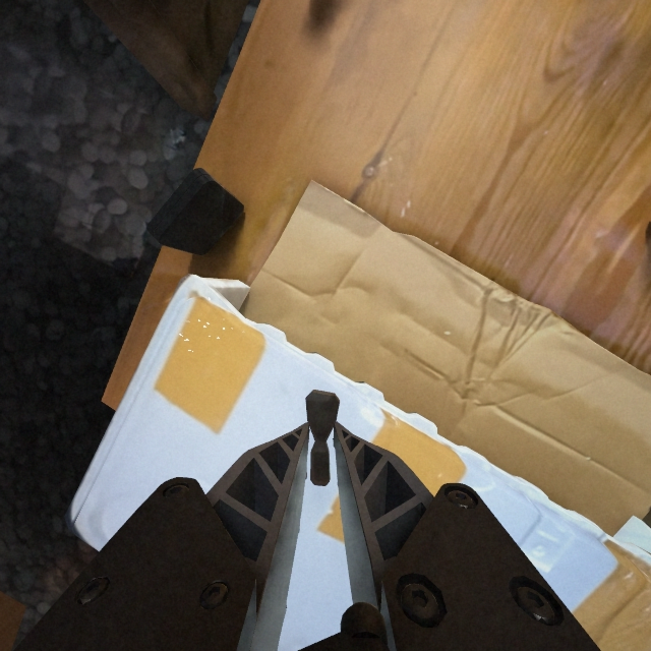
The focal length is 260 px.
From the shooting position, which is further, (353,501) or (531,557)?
(531,557)

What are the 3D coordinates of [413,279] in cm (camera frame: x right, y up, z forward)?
(6.8, 3.6, 20.5)

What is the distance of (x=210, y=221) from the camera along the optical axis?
199 mm

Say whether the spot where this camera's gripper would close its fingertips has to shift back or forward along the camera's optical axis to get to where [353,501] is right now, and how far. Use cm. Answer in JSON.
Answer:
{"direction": "back", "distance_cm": 5.5}

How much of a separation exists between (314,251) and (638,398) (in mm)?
266

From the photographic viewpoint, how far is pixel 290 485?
0.063m

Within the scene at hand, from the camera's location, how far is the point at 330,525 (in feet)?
0.510

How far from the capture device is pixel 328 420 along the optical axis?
0.110 meters

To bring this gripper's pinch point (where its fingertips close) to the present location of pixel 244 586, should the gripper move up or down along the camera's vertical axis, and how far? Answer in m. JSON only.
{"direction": "up", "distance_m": 0.016}

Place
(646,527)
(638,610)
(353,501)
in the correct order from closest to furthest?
1. (353,501)
2. (638,610)
3. (646,527)

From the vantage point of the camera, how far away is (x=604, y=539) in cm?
15.0

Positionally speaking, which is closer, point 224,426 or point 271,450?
point 271,450

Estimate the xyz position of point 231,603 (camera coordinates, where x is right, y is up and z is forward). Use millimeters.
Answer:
(-12, -34, 32)

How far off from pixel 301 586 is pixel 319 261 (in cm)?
21.8

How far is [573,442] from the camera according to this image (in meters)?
0.208

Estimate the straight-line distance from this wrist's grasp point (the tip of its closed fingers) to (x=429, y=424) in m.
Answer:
0.074

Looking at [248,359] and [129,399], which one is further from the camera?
[129,399]

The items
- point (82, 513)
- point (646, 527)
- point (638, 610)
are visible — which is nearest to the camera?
point (638, 610)

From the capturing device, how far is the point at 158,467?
0.165m

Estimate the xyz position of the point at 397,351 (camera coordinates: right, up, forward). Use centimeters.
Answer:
(5.9, -2.1, 21.6)

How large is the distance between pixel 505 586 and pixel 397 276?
0.621 ft

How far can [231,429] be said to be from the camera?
6.16 inches

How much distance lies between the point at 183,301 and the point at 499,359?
9.15 inches

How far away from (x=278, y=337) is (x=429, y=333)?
12.4cm

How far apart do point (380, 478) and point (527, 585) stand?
36 mm

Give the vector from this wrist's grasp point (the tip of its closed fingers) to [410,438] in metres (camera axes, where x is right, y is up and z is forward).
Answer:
(0.048, -0.012, 0.030)

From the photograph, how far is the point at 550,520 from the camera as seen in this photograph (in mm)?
142
